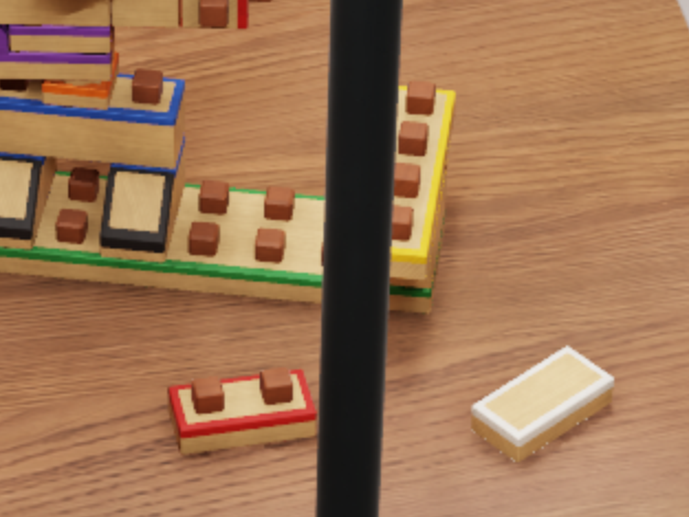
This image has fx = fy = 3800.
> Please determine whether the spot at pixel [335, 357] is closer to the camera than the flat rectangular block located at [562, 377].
yes
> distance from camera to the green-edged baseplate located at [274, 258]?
1.82 m
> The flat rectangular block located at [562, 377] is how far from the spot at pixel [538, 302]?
0.07 m
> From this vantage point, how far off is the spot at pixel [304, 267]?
1.82 m
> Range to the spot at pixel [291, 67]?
1.97 m
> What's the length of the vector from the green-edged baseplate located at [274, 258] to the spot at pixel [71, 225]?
0.10 m
